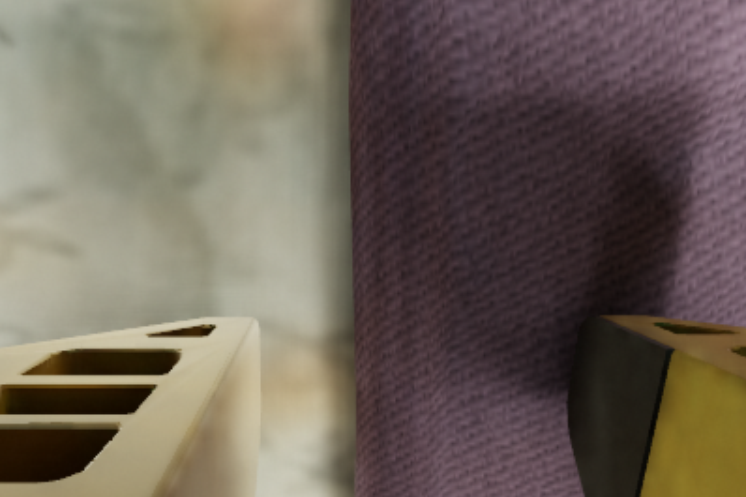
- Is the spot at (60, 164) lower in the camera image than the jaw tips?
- No
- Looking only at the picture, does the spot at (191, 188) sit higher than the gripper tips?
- Yes
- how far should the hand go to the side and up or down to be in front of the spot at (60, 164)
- Left: 0.038m, up: 0.022m
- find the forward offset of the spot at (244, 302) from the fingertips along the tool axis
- About 0.008m
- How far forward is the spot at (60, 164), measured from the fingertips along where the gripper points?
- About 0.006m
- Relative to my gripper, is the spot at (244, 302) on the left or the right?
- Left
